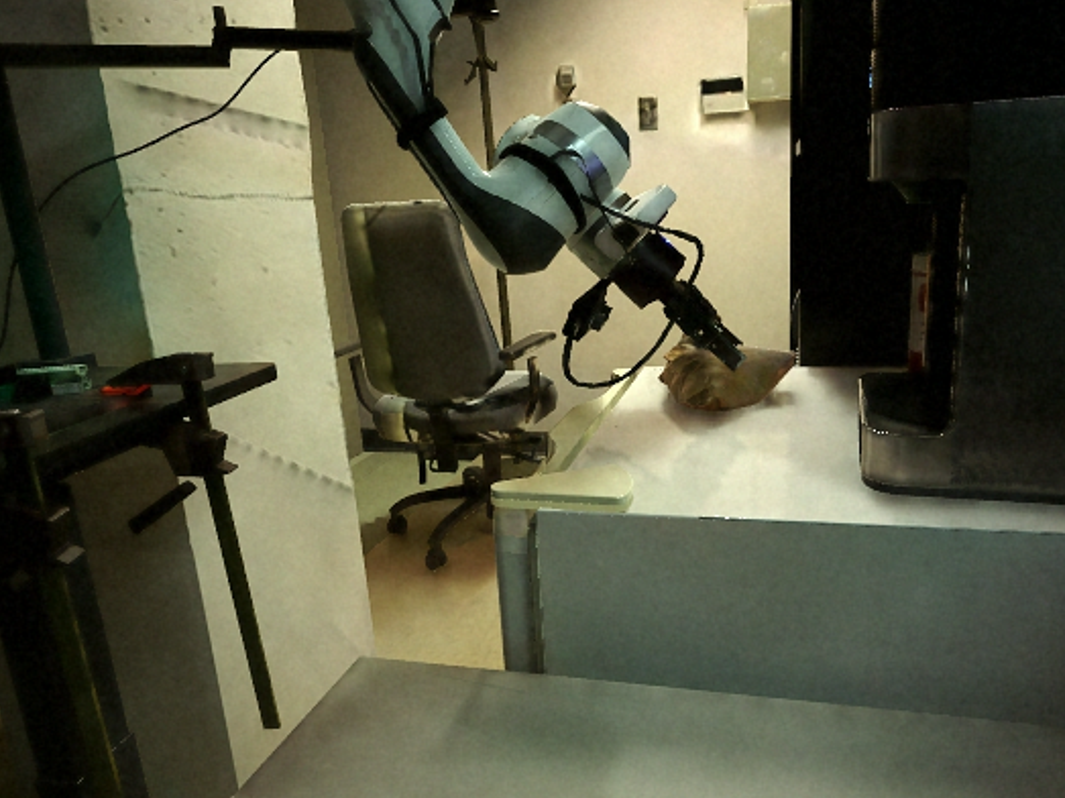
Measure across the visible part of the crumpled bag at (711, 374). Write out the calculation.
True span ≈ 12.9 cm
Opposite edges: (663, 367), (776, 384)
Apparent span = √((776 − 663)² + (384 − 367)²) = 114 px
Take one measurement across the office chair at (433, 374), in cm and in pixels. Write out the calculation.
True span ≈ 63.3 cm
Opposite edges: (358, 397), (555, 337)
Apparent span = √((555 − 358)² + (397 − 337)²) = 206 px
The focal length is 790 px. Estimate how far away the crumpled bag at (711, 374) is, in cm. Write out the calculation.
Distance from the camera = focal length × true span / apparent span = 790 × 12.9 / 114 = 89.4 cm
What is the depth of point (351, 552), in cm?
169.3
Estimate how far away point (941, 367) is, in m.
0.723
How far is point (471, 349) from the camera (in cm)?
203.5
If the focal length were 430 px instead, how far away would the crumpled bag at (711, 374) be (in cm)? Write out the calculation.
Distance from the camera = focal length × true span / apparent span = 430 × 12.9 / 114 = 48.7 cm
